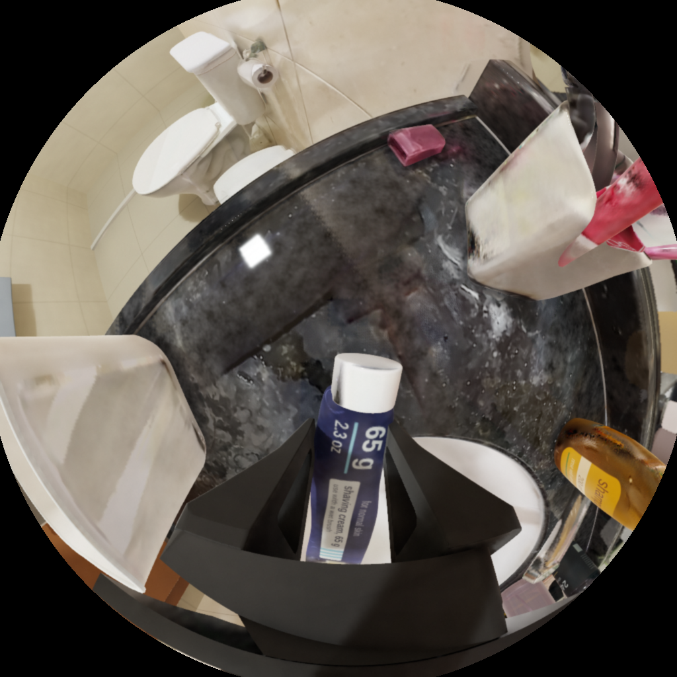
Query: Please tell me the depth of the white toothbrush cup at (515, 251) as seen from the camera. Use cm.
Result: 7.6 cm.
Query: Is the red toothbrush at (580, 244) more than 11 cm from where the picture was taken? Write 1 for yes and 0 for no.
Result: 0
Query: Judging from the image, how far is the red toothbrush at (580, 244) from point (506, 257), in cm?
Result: 3.7 cm.
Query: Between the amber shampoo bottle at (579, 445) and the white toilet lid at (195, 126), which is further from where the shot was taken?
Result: The white toilet lid.
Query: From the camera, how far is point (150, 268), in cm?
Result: 103.3 cm.
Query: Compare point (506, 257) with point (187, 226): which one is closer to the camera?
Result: Point (506, 257).
